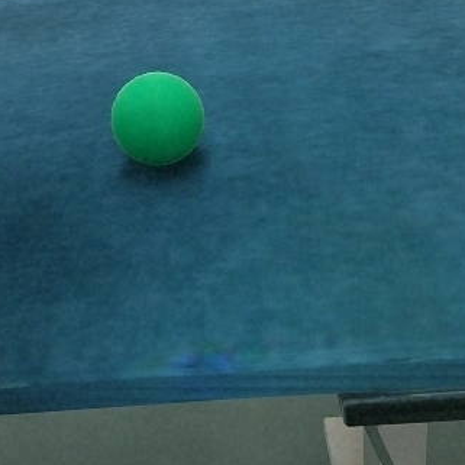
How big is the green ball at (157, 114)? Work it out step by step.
True size ~ 6.1 cm
Edges: (157, 72), (157, 164)
Apparent size = 164 - 72 = 92 px
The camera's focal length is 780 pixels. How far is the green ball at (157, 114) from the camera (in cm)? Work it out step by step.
Distance = focal length * true size / apparent size = 780 * 6.1 / 92 = 51.7 cm
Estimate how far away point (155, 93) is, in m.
0.502
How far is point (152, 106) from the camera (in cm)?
49.8
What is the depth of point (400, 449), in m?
0.813
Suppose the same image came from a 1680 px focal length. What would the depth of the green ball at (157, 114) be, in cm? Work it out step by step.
Distance = focal length * true size / apparent size = 1680 * 6.1 / 92 = 111.4 cm
